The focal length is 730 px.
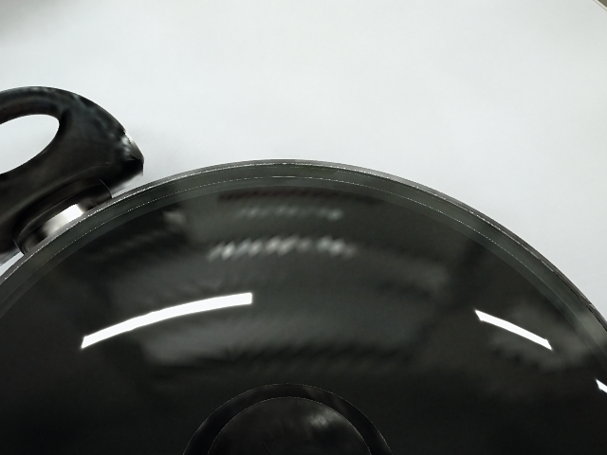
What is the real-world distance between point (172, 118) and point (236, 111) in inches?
1.47

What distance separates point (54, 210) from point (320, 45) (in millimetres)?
232

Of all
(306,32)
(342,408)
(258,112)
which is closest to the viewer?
(342,408)

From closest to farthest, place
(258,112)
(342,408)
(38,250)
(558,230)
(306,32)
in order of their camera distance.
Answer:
1. (342,408)
2. (38,250)
3. (558,230)
4. (258,112)
5. (306,32)

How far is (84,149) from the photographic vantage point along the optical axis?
281 mm

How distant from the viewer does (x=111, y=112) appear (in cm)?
42.3

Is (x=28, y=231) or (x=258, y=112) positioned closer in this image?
(x=28, y=231)

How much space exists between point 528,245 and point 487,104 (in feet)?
0.630

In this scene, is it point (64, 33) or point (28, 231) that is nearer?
point (28, 231)

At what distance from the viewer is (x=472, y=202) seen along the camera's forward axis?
1.318ft

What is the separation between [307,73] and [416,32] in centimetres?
7.6

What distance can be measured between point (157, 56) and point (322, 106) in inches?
4.18

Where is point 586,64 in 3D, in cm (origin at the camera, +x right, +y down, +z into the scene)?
(17.3, -9.9, 45.1)

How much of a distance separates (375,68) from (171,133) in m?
0.129

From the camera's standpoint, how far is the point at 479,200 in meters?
0.403

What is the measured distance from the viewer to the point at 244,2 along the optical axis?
46.7cm

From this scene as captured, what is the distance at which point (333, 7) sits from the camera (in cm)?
46.7

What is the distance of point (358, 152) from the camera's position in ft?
1.362

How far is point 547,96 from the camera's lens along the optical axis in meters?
0.438

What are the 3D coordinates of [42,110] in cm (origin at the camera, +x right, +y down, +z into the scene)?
(-10.4, -4.7, 28.9)

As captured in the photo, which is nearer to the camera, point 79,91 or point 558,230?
point 558,230

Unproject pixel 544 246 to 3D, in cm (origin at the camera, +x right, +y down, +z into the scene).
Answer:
(12.8, 1.0, 39.0)

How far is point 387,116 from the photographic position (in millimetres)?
428
